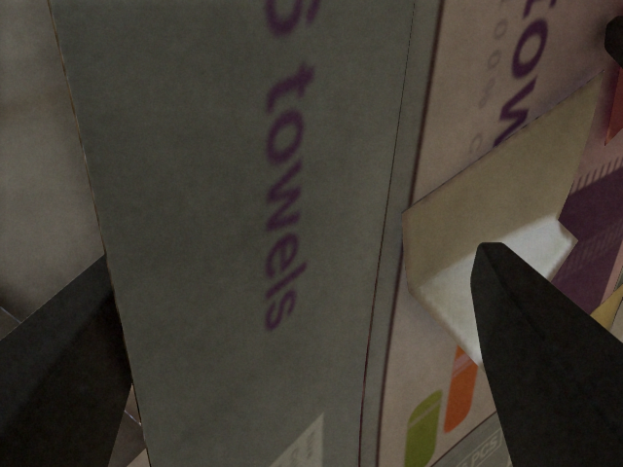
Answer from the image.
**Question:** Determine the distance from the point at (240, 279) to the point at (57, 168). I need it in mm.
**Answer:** That's roughly 51 millimeters.

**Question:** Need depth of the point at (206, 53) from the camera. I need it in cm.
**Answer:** Looks like 7.7 centimeters.

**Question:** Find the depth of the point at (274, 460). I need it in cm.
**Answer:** Estimated at 16.2 centimeters.

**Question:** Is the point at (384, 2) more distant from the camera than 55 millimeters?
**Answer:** Yes.

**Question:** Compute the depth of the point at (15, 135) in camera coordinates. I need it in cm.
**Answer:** Close to 11.9 centimeters.

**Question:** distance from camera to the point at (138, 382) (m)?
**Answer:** The point at (138, 382) sits about 0.098 meters away.

